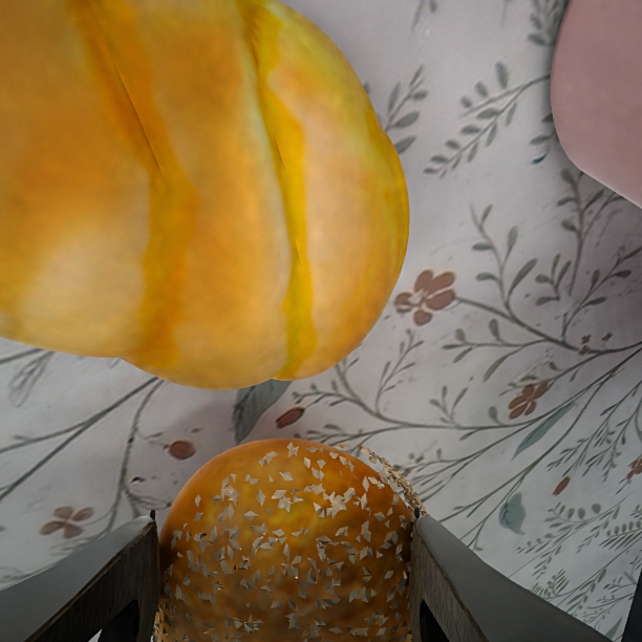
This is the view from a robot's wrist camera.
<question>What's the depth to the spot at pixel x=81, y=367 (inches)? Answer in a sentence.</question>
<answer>Its depth is about 6.7 inches.</answer>
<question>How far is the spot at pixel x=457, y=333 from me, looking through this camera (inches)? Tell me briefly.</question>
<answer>Maybe 8.9 inches.</answer>
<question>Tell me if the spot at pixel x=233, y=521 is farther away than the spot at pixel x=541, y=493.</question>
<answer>nope</answer>
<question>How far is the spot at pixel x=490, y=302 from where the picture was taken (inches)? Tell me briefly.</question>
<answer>About 8.9 inches from the camera.</answer>
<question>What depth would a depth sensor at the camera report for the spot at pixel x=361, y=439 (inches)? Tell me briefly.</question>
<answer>9.2 inches or so.</answer>
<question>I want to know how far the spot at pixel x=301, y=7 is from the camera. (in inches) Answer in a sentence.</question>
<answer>The depth is 5.8 inches.</answer>
